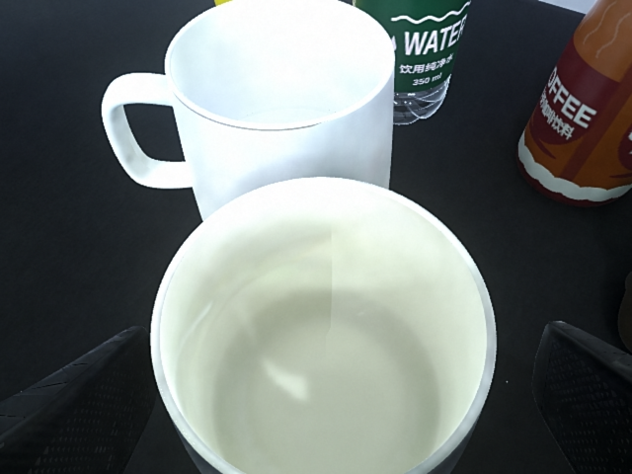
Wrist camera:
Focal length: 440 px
**Question:** Does point column 319, row 389 lie beyond 9 cm of the camera?
A: No
B: Yes
**Answer:** B

**Question:** Work out how far point column 453, row 172 is from the camera's viewpoint.
A: 47.7 cm
B: 24.5 cm
**Answer:** B

**Question:** Which one is closer to the lens, the blue-gray mug at column 332, row 330 or point column 31, row 140, in this image?
A: point column 31, row 140
B: the blue-gray mug at column 332, row 330
**Answer:** B

**Question:** For point column 65, row 413 and point column 21, row 190, which is farther from the camera?
A: point column 65, row 413
B: point column 21, row 190
**Answer:** B

